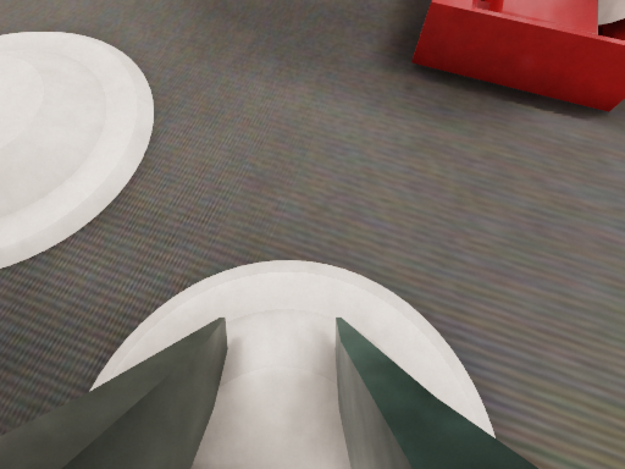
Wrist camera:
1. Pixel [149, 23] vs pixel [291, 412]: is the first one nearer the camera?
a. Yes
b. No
b
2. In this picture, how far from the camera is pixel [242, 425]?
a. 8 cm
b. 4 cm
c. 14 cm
a
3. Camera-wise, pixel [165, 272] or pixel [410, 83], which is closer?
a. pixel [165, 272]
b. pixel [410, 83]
a
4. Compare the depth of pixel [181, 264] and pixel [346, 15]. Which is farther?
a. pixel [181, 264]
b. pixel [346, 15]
b
